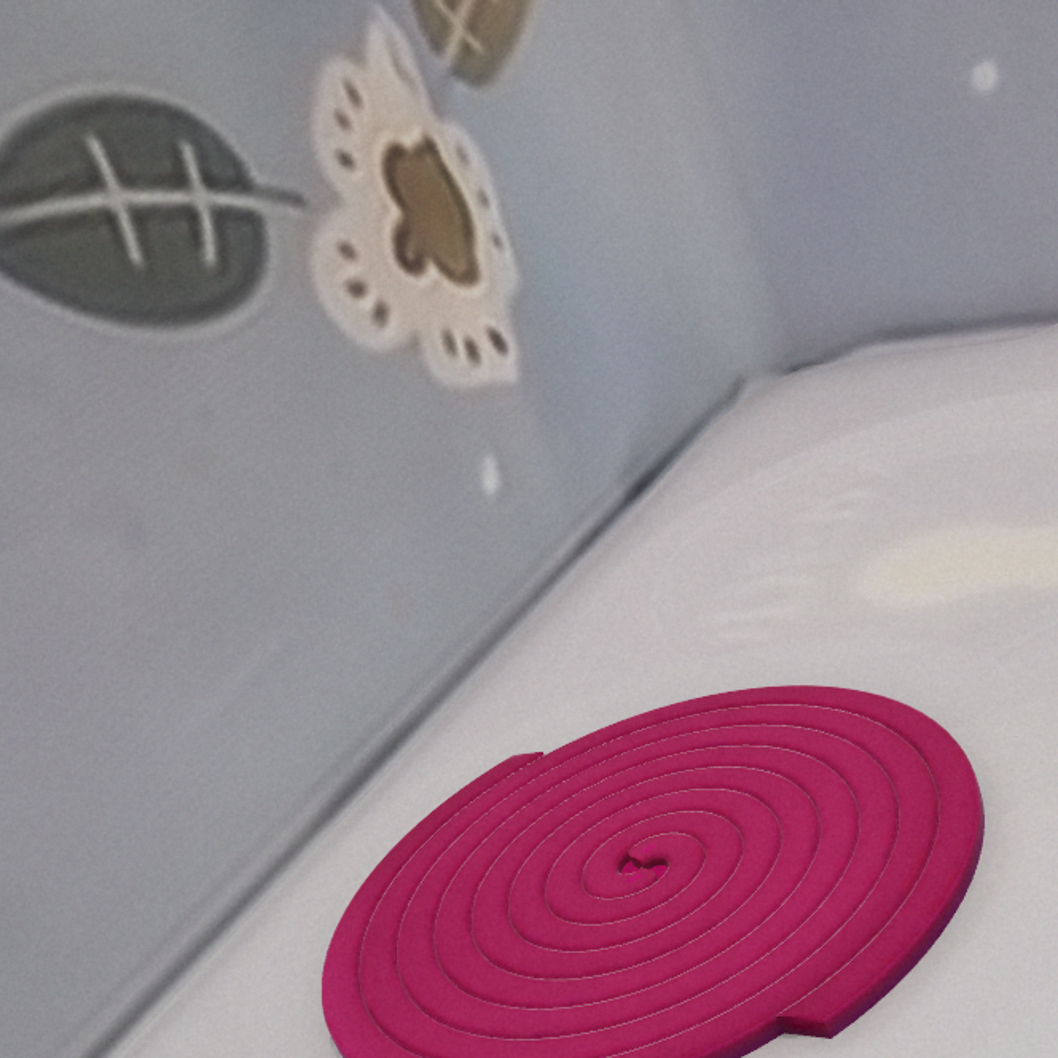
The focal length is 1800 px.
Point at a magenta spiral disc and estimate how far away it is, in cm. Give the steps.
Location: (521, 966)
Edge pixels: (322, 1006), (982, 798)
Size in the image = sqrt((982 - 322)**2 + (1006 - 798)**2) = 692 px
True size ~ 12.4 cm
Distance = focal length * true size / size in the image = 1800 * 12.4 / 692 = 32.3 cm
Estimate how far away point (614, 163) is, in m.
0.513
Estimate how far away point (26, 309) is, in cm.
33.0
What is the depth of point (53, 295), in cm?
33.5
